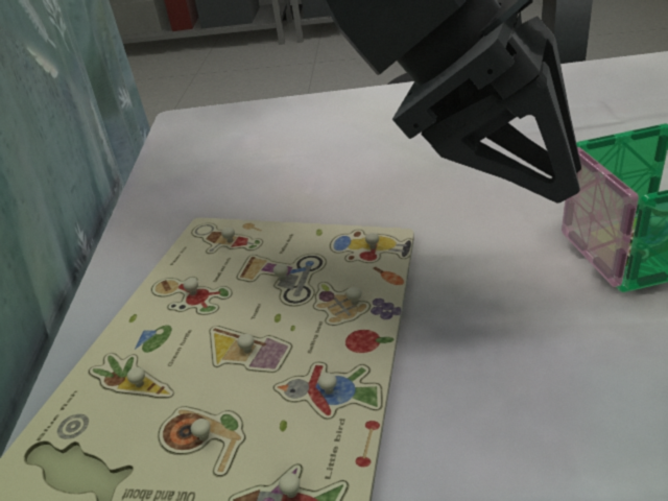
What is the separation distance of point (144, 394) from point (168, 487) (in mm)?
77

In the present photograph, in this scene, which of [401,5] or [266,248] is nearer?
[401,5]

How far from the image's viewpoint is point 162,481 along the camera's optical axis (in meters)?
0.352

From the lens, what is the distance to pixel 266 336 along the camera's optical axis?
0.438 meters

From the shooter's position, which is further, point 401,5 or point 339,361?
point 339,361

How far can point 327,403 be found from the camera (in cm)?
38.4

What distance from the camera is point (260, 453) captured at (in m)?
0.360

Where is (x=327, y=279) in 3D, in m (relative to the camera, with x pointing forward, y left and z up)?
(0.482, 0.005, -0.022)

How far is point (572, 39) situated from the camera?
2.763 feet

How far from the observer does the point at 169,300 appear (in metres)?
0.484

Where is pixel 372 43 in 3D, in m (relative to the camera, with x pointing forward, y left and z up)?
(0.309, -0.019, 0.101)

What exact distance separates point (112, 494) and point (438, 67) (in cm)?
29.0

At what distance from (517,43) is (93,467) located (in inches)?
12.83

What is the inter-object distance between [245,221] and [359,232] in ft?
0.348

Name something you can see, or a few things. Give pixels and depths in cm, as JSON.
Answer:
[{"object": "pink square tile", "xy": [601, 237], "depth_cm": 43.9}, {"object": "wooden peg puzzle board", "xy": [168, 344], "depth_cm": 44.3}]

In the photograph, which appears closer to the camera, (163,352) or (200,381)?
(200,381)

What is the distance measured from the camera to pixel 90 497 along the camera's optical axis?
1.145 ft

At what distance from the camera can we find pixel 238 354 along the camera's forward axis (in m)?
0.427
